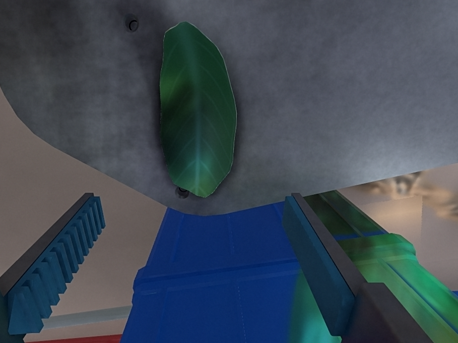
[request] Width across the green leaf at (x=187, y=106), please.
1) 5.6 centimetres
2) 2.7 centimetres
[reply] 1) 5.6 centimetres
